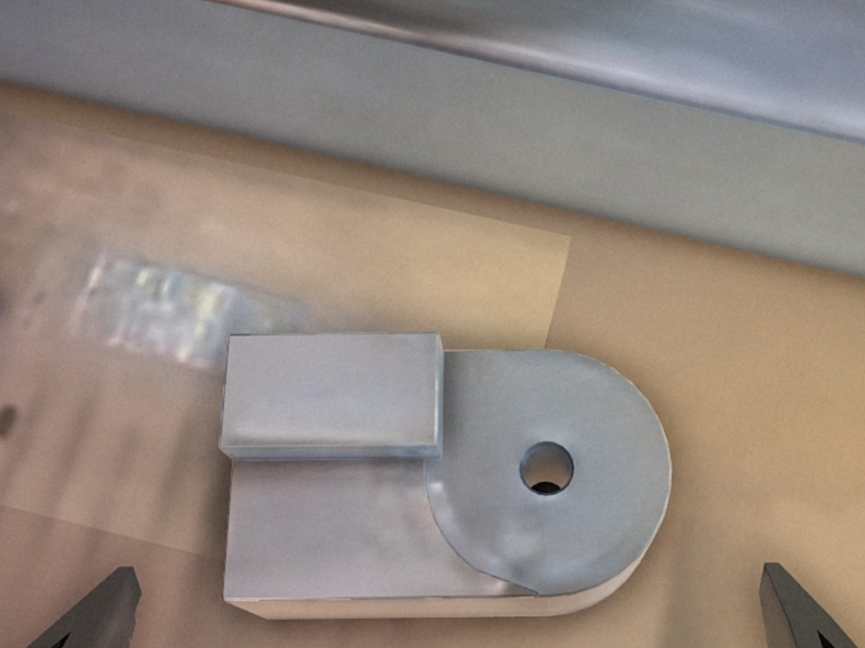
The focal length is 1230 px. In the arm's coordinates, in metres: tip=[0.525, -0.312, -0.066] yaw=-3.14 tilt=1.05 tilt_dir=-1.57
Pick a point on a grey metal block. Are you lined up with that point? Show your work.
Grey metal block: at (394, 509)
Where the gripper would land, going straight down: (462, 598)
Gap right in the picture: about -0.006 m
Gap up in the picture: about 0.006 m
Picture right, in the arm's axes = (cos(yaw), sin(yaw)) = (cos(-3.14), sin(-3.14)) = (-1.000, -0.002)
Picture up, in the arm's axes = (-sin(yaw), cos(yaw)) = (0.002, -1.000)
Move = gap right * picture right + gap up * picture up = -0.006 * (-1.000, -0.002) + 0.006 * (0.002, -1.000) = (0.006, -0.006) m
Goal = tip + move = (0.525, -0.312) + (0.006, -0.006) = (0.531, -0.318) m
Length of the move = sqrt(0.006^2 + (-0.006)^2) = 0.008 m
Lined up (within 0.02 m)? 0.008 < 0.02, so yes
